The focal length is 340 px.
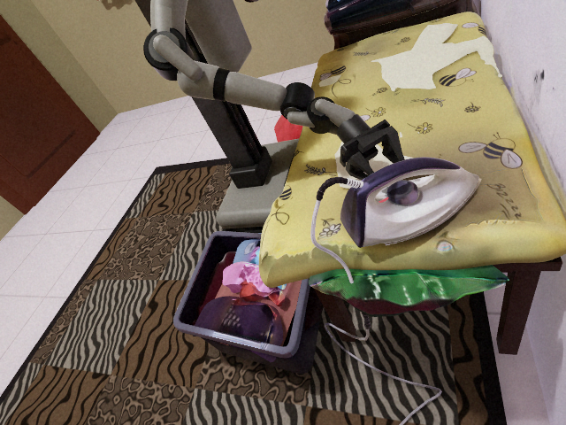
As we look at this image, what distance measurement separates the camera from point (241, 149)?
1.30 meters

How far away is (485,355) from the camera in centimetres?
88.9

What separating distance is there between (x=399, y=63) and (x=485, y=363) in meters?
0.88

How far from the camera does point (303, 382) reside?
39.34 inches

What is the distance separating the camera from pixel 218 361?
1.14m

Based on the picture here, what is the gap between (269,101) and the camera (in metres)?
0.70

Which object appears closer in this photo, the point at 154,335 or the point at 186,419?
the point at 186,419

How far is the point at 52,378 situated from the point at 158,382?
511 mm

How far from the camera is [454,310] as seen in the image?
99.1 centimetres

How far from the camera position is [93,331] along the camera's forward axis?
1.43 m

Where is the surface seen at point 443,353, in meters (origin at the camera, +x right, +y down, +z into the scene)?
(0.432, 0.380, 0.925)

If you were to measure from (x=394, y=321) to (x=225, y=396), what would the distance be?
1.843 ft

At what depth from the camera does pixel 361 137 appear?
0.63 metres

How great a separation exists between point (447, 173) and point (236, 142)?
0.84 metres

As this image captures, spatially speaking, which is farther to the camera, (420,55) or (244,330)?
(420,55)

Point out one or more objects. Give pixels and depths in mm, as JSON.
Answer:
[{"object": "laundry basket", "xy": [296, 346], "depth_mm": 847}]

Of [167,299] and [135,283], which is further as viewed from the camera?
[135,283]

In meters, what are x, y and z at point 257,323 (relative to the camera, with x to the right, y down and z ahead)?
(-0.068, 0.299, 0.927)
